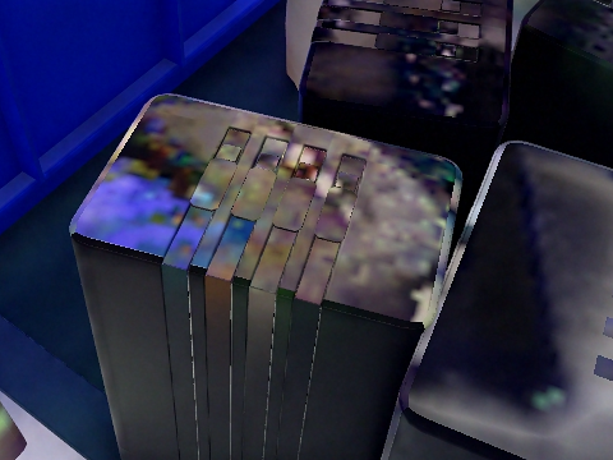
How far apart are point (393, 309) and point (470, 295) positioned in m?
0.022

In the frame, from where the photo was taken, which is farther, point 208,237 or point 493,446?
point 208,237

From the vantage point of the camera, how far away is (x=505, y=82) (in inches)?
10.50

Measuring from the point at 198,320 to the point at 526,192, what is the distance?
0.341 feet

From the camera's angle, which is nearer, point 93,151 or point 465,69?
point 465,69

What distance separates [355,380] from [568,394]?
6.0 centimetres

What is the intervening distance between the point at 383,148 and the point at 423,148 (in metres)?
0.022

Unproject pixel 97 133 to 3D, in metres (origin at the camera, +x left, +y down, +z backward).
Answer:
(0.106, -0.049, -0.401)

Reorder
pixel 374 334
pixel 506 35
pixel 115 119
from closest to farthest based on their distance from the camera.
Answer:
1. pixel 374 334
2. pixel 506 35
3. pixel 115 119

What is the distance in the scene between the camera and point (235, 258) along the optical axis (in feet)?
0.710

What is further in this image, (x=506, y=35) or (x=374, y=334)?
(x=506, y=35)

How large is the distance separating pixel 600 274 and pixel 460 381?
0.054 m

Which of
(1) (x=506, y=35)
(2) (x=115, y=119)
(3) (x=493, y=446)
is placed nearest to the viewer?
(3) (x=493, y=446)

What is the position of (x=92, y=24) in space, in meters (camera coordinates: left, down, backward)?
(0.101, -0.097, -0.373)

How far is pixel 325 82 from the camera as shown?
0.864 feet

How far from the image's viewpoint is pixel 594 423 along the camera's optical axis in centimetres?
19.3

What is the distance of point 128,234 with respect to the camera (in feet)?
0.718

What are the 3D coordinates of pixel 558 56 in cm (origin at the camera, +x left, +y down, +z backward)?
(-8.9, -6.1, -28.2)

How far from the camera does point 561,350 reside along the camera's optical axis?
0.672 feet

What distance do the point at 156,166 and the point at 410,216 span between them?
7.7 cm

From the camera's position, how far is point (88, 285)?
23.2cm

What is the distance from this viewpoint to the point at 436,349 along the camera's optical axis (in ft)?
0.671

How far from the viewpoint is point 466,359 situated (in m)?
0.203
